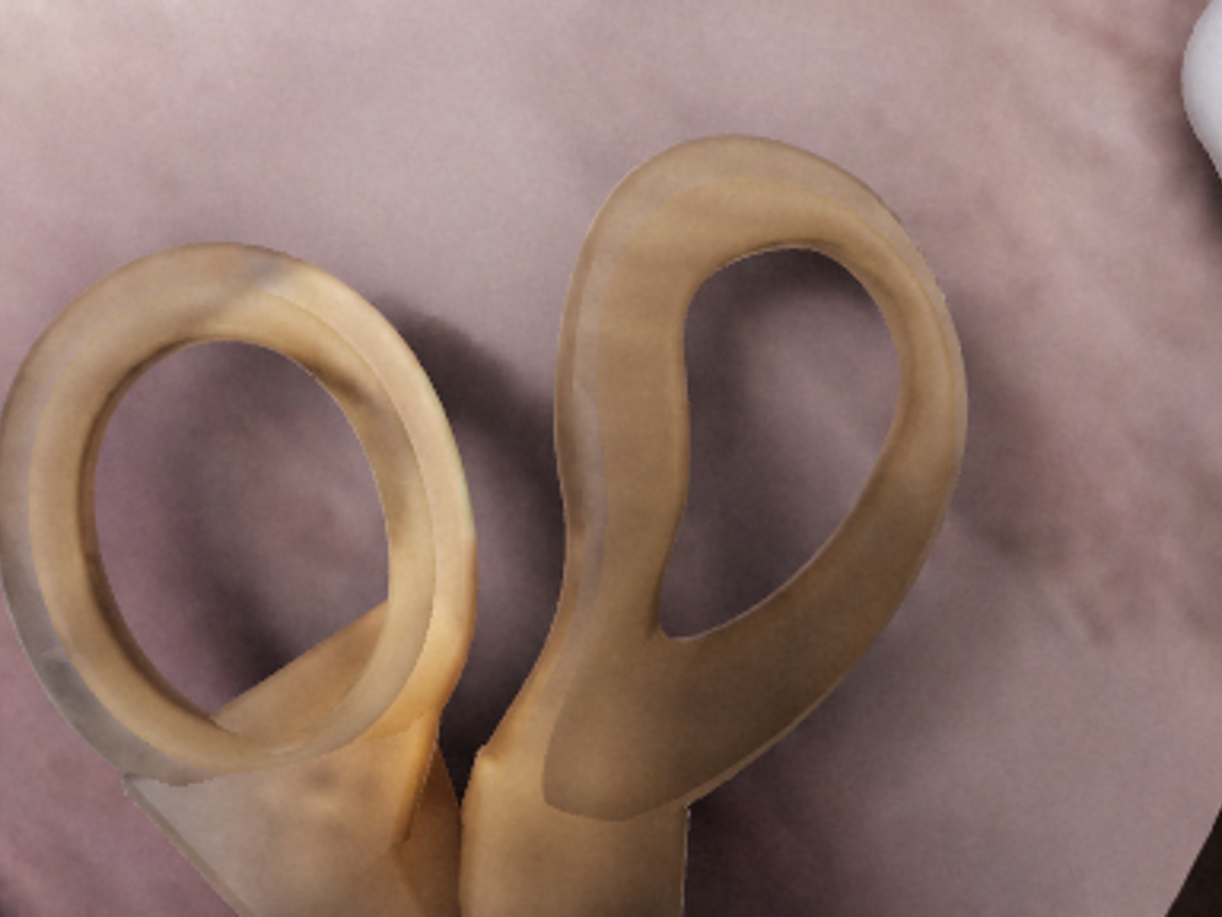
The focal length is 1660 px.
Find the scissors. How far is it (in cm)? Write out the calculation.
Position in the image: (596, 717)
Endpoints: (28, 663), (960, 470)
Span in the image = sqrt((960 - 28)^2 + (663 - 470)^2) = 952 px
Actual span: about 8.5 cm
Distance from the camera = focal length * actual span / span in the image = 1660 * 8.5 / 952 = 14.8 cm
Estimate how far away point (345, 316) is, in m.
0.15
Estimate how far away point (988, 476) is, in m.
0.19
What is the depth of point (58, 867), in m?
0.18
